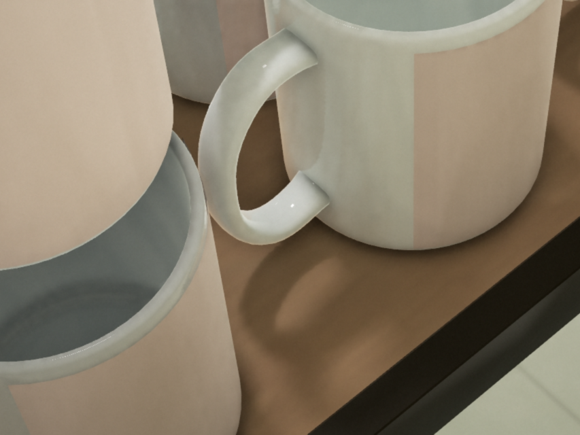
Report the depth value at the mug @ (x=392, y=162). Report lengths in centimetres. Just the number. 40.9
Need depth of pixel (x=207, y=121) from the camera. Report lengths in centimetres. Just the number. 39.0
What is the depth value of pixel (x=564, y=43)? Report lengths in centimetres. Just the number. 49.1
What's the distance between the mug @ (x=392, y=162) and pixel (x=564, y=43)? Report lengths in centimetres. Just the number. 11.2
Give me the depth of pixel (x=297, y=359). Report lengths in centimetres. Just the number. 42.8
How far off is pixel (x=103, y=261) from whoever took this picture? Report lengths in centimetres. Just the number. 42.5
